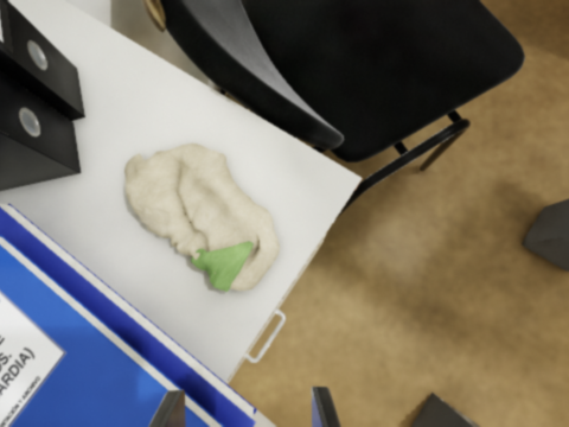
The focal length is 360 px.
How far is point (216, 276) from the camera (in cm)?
37.1
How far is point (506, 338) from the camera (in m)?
0.978
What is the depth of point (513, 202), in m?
1.043
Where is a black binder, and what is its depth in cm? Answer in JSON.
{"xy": [19, 56], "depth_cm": 35.6}
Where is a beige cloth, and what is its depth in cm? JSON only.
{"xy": [213, 218], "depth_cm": 39.5}
